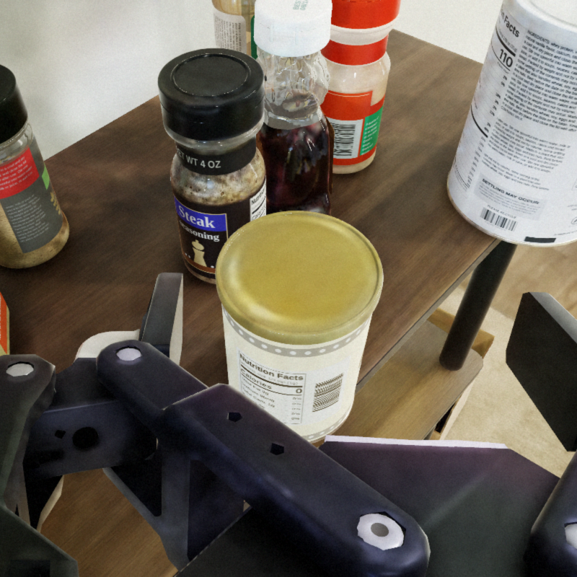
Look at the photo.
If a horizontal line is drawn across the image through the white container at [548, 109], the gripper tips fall below it.
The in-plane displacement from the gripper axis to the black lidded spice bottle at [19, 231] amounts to 16.4 centimeters left and 5.4 centimeters down.
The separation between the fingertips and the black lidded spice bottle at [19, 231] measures 26.3 centimeters.
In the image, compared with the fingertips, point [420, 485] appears lower.
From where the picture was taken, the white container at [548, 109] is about 32.5 centimeters away.
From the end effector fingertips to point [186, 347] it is 19.6 centimeters.
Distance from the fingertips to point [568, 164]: 24.4 centimeters.
